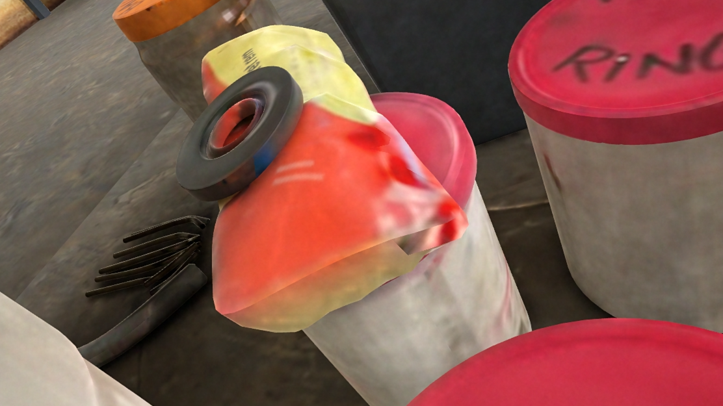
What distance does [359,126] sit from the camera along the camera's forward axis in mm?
166

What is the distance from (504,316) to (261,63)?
0.471 ft

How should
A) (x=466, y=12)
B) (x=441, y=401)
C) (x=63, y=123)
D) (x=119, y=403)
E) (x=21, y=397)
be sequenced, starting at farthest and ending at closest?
(x=63, y=123) → (x=466, y=12) → (x=441, y=401) → (x=119, y=403) → (x=21, y=397)

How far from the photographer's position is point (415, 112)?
0.209 meters

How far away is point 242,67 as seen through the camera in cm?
23.9

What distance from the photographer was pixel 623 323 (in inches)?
4.37

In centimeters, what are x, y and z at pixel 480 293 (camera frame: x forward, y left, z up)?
(19.1, -4.2, -3.2)

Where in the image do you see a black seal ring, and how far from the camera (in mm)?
[213, 167], 174 mm

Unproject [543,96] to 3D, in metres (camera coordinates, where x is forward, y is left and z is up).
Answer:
(0.180, -0.061, 0.036)

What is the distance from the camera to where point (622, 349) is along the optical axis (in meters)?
0.109

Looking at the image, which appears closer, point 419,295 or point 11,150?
point 419,295

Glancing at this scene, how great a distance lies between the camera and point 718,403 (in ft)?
0.309

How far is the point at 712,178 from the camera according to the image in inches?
6.34

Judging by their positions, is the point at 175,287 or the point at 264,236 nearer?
the point at 264,236

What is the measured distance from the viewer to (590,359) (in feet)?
0.361

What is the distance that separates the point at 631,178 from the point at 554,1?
9.0cm

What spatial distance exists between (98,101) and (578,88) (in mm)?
839

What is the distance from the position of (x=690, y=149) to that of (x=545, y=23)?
0.277 feet
